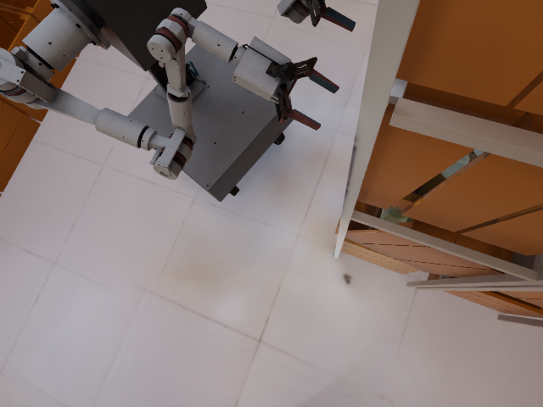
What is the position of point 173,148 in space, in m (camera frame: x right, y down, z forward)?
(-0.247, -0.138, 0.857)

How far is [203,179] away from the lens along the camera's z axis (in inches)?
57.89

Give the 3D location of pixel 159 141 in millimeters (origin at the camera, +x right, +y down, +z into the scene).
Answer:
(-292, -162, 885)

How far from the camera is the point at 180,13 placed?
23.69 inches

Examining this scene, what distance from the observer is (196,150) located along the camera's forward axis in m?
1.509

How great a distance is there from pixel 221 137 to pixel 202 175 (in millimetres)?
191

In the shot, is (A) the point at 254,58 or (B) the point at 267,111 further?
(B) the point at 267,111

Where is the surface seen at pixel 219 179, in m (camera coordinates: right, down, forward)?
(-0.224, -0.104, 1.463)

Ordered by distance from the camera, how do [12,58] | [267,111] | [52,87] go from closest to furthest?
[12,58] → [52,87] → [267,111]

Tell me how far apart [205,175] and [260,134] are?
303mm

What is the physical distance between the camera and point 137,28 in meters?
0.873

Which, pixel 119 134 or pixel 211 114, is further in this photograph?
pixel 211 114

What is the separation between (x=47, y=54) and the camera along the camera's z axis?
78.5cm

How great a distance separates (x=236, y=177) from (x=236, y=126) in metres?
0.235

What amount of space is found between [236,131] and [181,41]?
2.967ft

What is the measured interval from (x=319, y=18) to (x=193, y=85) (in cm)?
106.7

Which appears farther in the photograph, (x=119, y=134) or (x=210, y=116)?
(x=210, y=116)

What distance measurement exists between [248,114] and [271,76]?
90.7 cm

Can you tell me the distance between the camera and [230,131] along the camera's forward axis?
4.948 feet

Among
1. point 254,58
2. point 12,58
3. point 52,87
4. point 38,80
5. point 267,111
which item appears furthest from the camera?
point 267,111

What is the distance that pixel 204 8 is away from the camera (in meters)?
1.002

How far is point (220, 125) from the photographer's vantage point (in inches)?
59.97

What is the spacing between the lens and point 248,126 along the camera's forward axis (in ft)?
4.928
